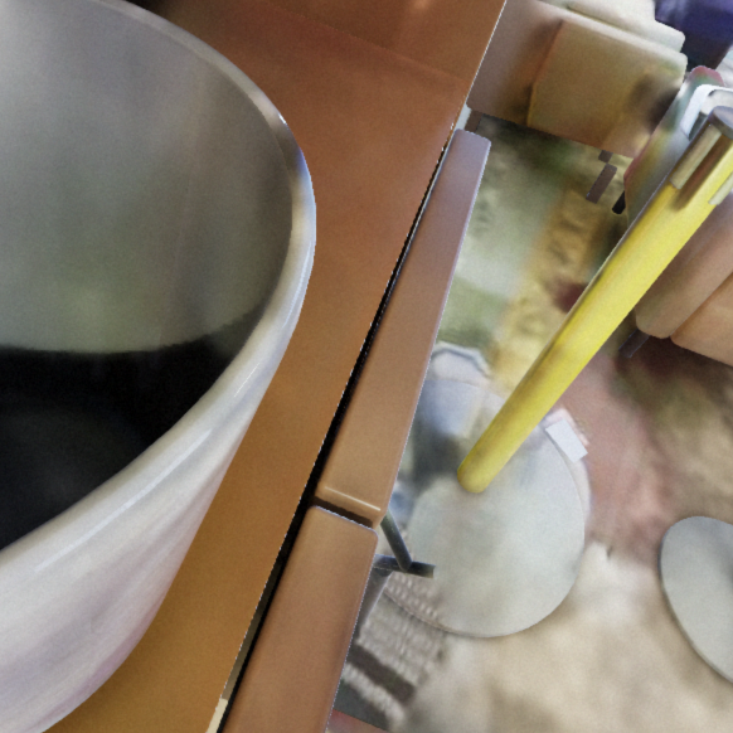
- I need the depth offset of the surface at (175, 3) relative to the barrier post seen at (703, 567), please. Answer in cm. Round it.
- approx. -118cm
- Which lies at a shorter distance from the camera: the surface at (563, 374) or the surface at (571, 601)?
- the surface at (563, 374)
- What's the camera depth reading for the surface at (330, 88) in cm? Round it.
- approx. 19cm
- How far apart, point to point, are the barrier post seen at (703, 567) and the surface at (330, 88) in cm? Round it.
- approx. 149cm
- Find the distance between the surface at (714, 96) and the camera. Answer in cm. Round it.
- approx. 128cm
